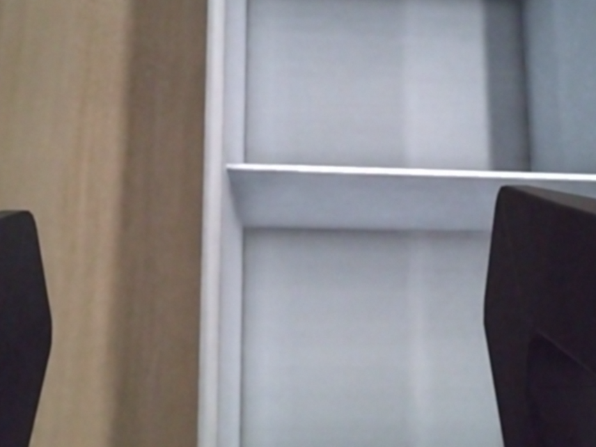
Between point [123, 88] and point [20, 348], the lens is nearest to point [20, 348].
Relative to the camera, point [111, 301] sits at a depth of 0.198m.
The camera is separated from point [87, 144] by 0.204m.
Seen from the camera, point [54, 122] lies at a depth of 0.204m.
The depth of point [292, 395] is 0.190m.
